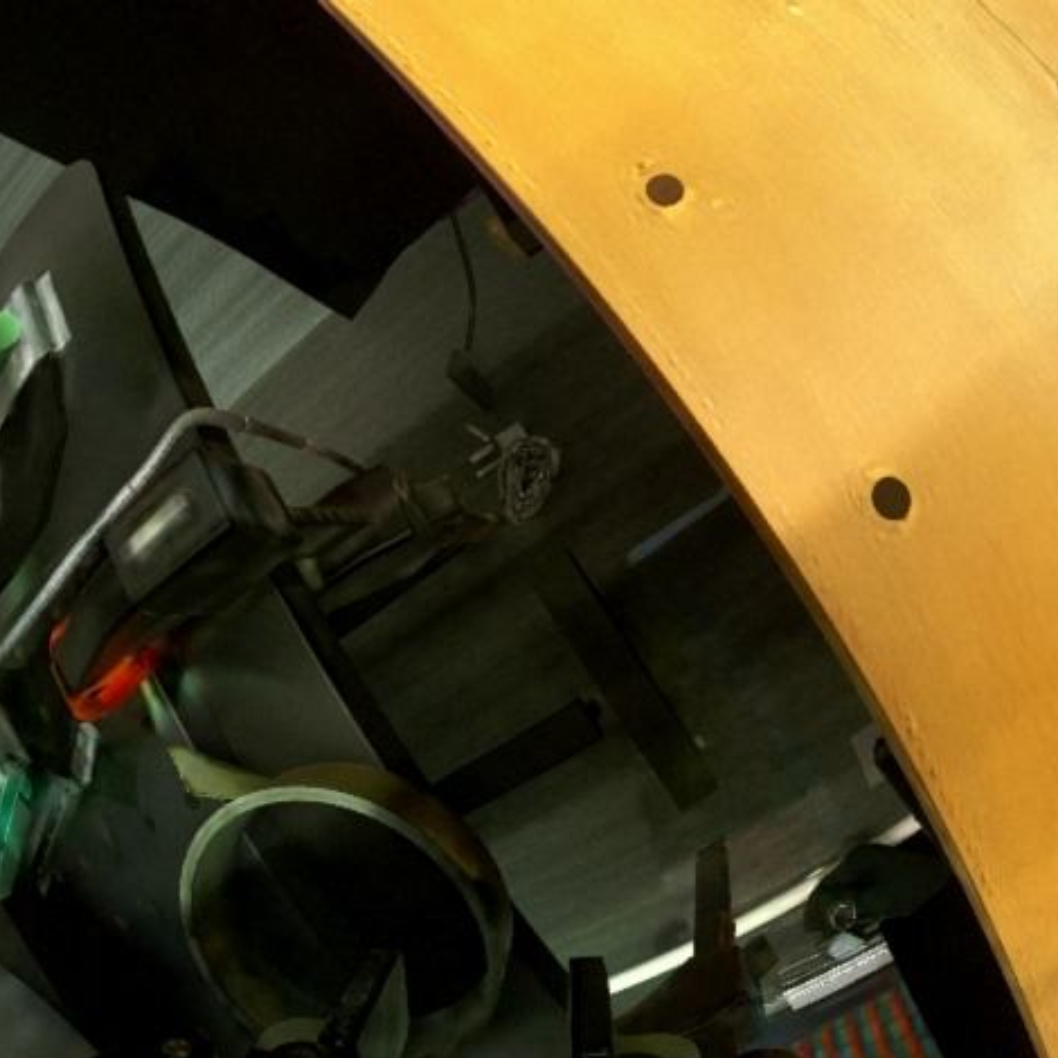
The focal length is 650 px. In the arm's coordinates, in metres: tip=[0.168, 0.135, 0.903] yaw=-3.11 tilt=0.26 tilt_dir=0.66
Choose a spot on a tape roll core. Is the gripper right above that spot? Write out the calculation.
Tape roll core: at (257, 993)
Where the gripper would land: (651, 584)
Gap right in the image ≈ -0.069 m
Gap up in the image ≈ -0.029 m
Image right, in the arm's axes = (cos(yaw), sin(yaw)) = (cos(-3.11), sin(-3.11)) = (-1.000, -0.032)
Image up, in the arm's axes = (-sin(yaw), cos(yaw)) = (0.032, -1.000)
Move = gap right * image right + gap up * image up = -0.069 * (-1.000, -0.032) + (-0.029) * (0.032, -1.000) = (0.068, 0.031) m
New position = tip + move = (0.168, 0.135) + (0.068, 0.031) = (0.236, 0.166) m
Distance to move = sqrt(0.068^2 + 0.031^2) = 0.075 m
Lined up (within 0.02 m)? 0.075 >= 0.02, so no
